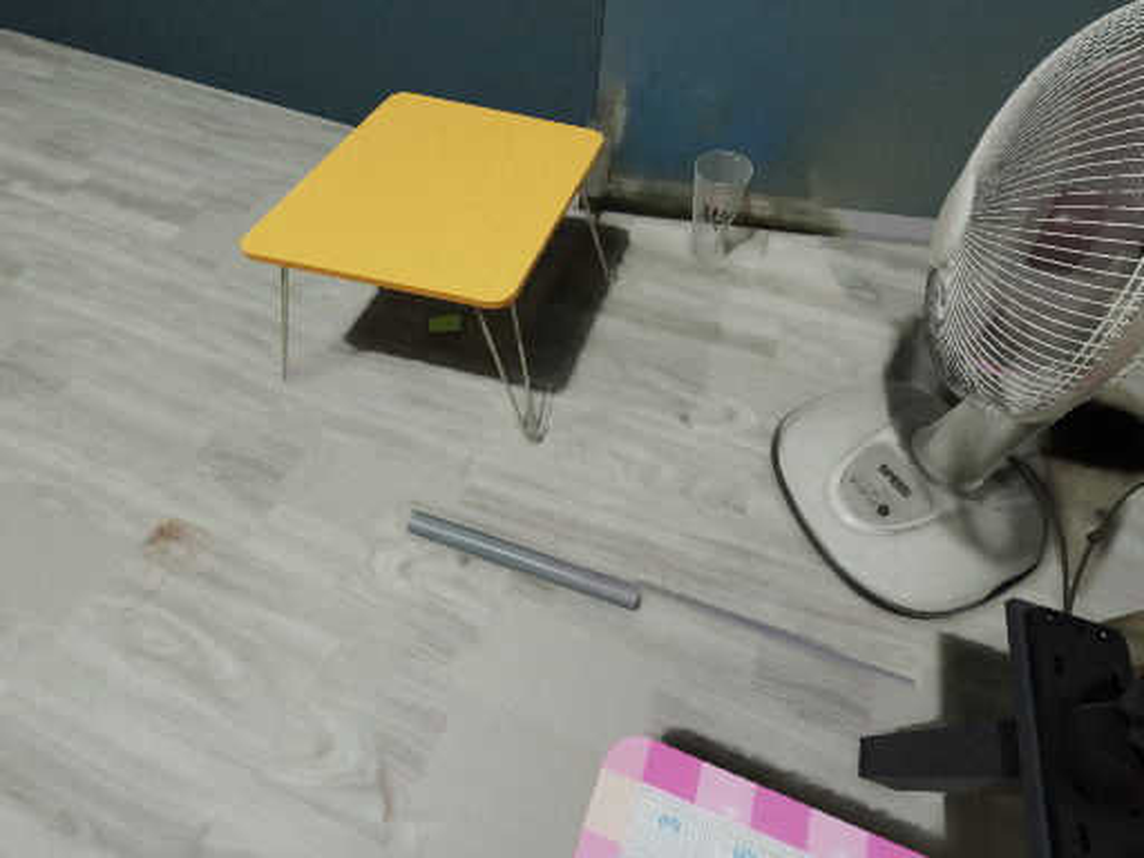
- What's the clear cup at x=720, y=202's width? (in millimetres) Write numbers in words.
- Eighty-three millimetres
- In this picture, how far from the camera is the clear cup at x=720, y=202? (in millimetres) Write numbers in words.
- Nine hundred seventy-four millimetres
